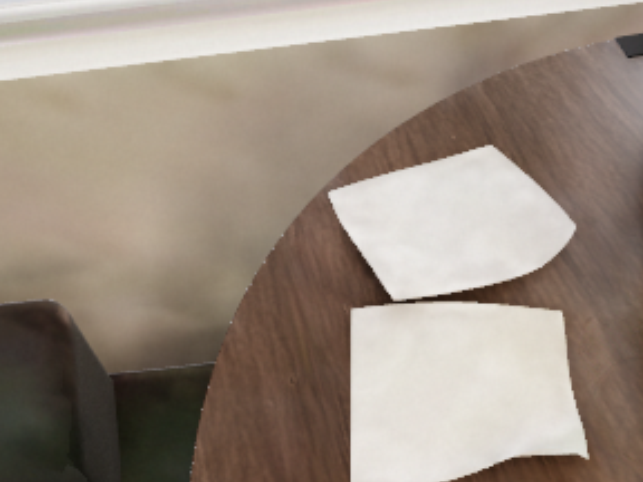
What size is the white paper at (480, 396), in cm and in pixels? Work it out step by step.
Real size ≈ 12.2 cm
Opposite edges: (351, 396), (573, 396)
Size in pixels = 573 - 351 = 222 px
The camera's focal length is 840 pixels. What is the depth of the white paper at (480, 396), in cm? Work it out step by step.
Distance = focal length * real size / size in pixels = 840 * 12.2 / 222 = 46.2 cm
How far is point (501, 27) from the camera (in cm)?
106.2
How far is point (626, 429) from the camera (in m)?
0.446
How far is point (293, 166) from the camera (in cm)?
118.3
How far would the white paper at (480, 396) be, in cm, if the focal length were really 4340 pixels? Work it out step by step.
Distance = focal length * real size / size in pixels = 4340 * 12.2 / 222 = 238.5 cm
